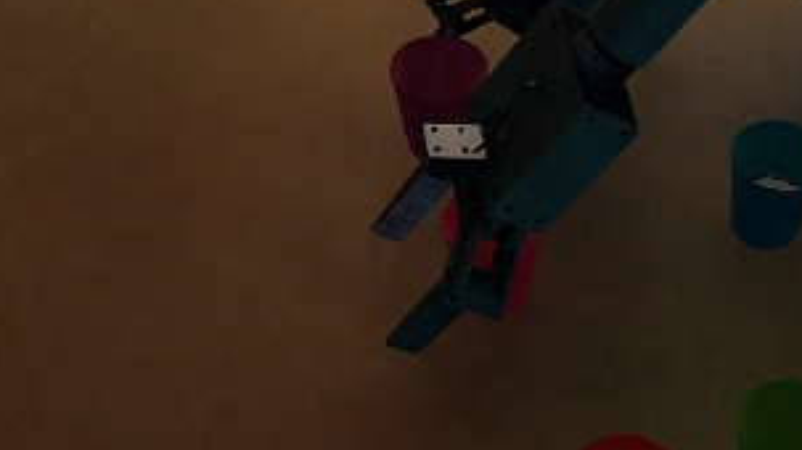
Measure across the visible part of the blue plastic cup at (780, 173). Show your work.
True size ≈ 10.3 cm
Edge pixels: (780, 119), (780, 248)
Size in pixels = 248 - 119 = 129 px
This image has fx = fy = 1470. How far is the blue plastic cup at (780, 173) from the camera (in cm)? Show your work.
Distance = focal length * true size / size in pixels = 1470 * 10.3 / 129 = 117.4 cm
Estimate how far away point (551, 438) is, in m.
1.06
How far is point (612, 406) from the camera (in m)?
1.08
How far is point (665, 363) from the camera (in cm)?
111.0
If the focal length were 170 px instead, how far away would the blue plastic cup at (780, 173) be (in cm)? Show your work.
Distance = focal length * true size / size in pixels = 170 * 10.3 / 129 = 13.6 cm
